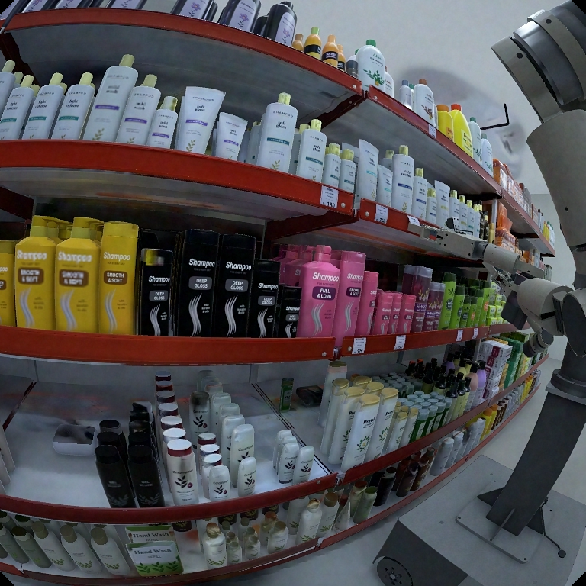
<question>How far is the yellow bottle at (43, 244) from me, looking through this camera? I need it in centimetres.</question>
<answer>31.2</answer>
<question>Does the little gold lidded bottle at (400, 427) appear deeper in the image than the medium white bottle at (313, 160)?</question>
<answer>yes</answer>
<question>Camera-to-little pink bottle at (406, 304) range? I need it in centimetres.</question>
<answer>71.6</answer>
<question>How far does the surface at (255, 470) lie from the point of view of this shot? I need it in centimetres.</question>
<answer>47.3</answer>
